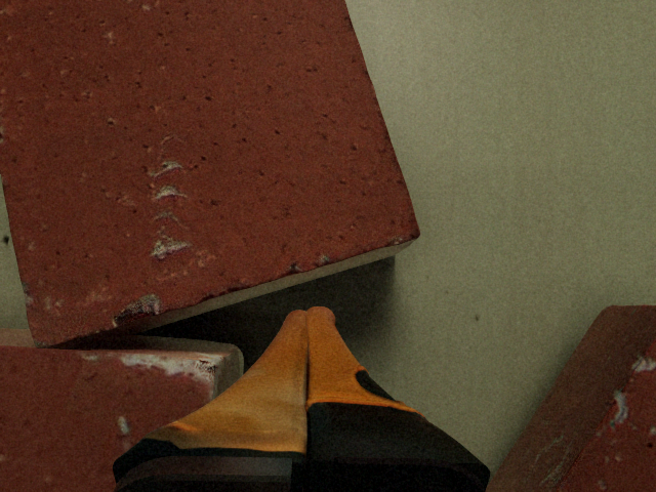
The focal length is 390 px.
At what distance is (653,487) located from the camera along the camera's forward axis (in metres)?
0.098

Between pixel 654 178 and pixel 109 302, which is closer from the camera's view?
pixel 109 302

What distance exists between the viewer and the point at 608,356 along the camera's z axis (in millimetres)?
122

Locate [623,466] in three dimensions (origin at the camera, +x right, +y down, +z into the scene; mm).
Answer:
(75, 56, 100)

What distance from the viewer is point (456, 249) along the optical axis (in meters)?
0.170

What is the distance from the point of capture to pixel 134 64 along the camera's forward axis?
0.413 feet

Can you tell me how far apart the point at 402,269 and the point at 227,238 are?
0.081 metres

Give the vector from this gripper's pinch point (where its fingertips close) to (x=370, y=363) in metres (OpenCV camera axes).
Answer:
(0.024, 0.020, 0.038)

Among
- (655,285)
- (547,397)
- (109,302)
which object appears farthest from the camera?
(655,285)

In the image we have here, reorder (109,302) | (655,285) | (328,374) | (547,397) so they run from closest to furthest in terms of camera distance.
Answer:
(328,374)
(109,302)
(547,397)
(655,285)

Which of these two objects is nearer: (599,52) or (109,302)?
(109,302)

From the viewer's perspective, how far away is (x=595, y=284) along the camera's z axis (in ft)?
0.552

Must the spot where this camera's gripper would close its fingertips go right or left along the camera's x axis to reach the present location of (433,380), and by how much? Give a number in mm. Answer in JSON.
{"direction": "right", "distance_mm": 49}

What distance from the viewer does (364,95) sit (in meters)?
0.124

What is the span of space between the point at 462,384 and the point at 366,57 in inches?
5.93

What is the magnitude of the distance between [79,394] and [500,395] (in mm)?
151

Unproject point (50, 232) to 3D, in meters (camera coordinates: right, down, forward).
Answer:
(-0.083, -0.004, 0.118)

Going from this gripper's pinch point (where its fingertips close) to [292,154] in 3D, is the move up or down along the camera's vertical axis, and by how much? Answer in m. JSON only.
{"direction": "up", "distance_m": 0.057}

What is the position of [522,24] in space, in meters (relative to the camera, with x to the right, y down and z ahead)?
(0.092, -0.105, 0.186)

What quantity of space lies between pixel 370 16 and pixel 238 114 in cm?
10.3

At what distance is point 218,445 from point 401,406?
32 millimetres

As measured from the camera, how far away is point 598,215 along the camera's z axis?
0.173 meters

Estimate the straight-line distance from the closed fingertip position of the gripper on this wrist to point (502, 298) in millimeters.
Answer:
91

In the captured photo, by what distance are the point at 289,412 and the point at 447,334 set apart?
115 millimetres

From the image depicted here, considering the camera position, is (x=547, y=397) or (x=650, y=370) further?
(x=547, y=397)

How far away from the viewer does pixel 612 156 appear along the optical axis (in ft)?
0.580

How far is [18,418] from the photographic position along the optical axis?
0.365ft
